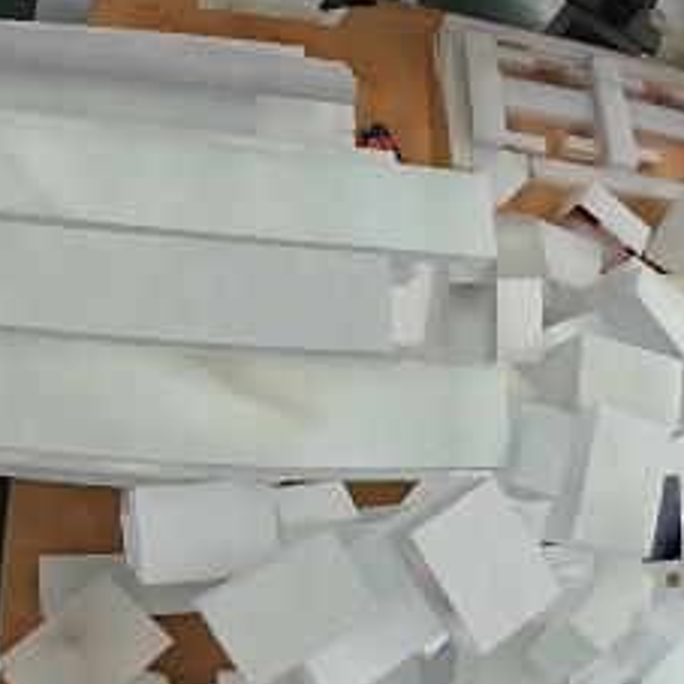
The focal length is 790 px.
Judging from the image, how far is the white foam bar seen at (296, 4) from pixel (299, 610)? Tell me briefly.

The distance is about 29.3 in.

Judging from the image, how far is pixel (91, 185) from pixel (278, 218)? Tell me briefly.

The distance is about 6.0 in.

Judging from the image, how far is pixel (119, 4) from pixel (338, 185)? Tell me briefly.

The distance is about 21.9 in.

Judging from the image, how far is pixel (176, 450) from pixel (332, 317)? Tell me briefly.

The distance is about 5.9 in.

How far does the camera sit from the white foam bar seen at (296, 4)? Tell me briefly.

Around 37.3 in.

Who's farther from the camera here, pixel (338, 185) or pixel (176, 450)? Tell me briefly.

Pixel (338, 185), by depth.

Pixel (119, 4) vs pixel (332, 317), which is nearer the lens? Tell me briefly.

Pixel (332, 317), it seems.

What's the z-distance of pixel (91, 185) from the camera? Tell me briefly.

It's roughly 23.1 in from the lens.

